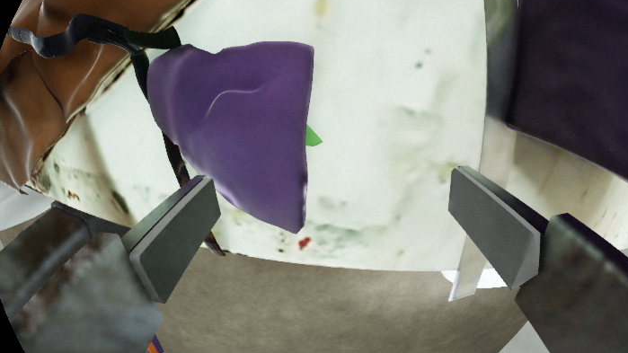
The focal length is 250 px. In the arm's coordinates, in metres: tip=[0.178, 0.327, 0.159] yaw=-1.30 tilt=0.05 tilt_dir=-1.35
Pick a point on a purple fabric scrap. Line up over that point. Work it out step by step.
Purple fabric scrap: pixel (221, 136)
Where the gripper would land: (324, 136)
Gap right in the picture ~ -0.058 m
Gap up in the picture ~ 0.009 m
Picture right, in the arm's axes = (cos(yaw), sin(yaw)) = (cos(-1.30), sin(-1.30)) = (0.267, -0.964)
Picture up, in the arm's axes = (-sin(yaw), cos(yaw)) = (0.964, 0.267)
Move = gap right * picture right + gap up * picture up = -0.058 * (0.267, -0.964) + 0.009 * (0.964, 0.267) = (-0.007, 0.058) m
New position = tip + move = (0.178, 0.327) + (-0.007, 0.058) = (0.171, 0.385) m
Distance to move = sqrt((-0.007)**2 + 0.058**2) = 0.058 m
Lined up already (within 0.02 m)? 0.058 >= 0.02, so no
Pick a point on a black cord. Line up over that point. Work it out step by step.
Black cord: pixel (113, 39)
Where the gripper would land: (324, 136)
Gap right in the picture ~ -0.119 m
Gap up in the picture ~ 0.076 m
Picture right, in the arm's axes = (cos(yaw), sin(yaw)) = (cos(-1.30), sin(-1.30)) = (0.267, -0.964)
Picture up, in the arm's axes = (-sin(yaw), cos(yaw)) = (0.964, 0.267)
Move = gap right * picture right + gap up * picture up = -0.119 * (0.267, -0.964) + 0.076 * (0.964, 0.267) = (0.041, 0.135) m
New position = tip + move = (0.178, 0.327) + (0.041, 0.135) = (0.219, 0.462) m
Distance to move = sqrt(0.041**2 + 0.135**2) = 0.141 m
Lined up already (within 0.02 m)? 0.141 >= 0.02, so no
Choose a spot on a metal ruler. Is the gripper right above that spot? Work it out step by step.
Metal ruler: pixel (495, 110)
Where the gripper would land: (324, 136)
Gap right in the picture ~ 0.123 m
Gap up in the picture ~ 0.020 m
Picture right, in the arm's axes = (cos(yaw), sin(yaw)) = (cos(-1.30), sin(-1.30)) = (0.267, -0.964)
Picture up, in the arm's axes = (-sin(yaw), cos(yaw)) = (0.964, 0.267)
Move = gap right * picture right + gap up * picture up = 0.123 * (0.267, -0.964) + 0.020 * (0.964, 0.267) = (0.052, -0.113) m
New position = tip + move = (0.178, 0.327) + (0.052, -0.113) = (0.230, 0.214) m
Distance to move = sqrt(0.052**2 + (-0.113)**2) = 0.124 m
Lined up (within 0.02 m)? 0.124 >= 0.02, so no
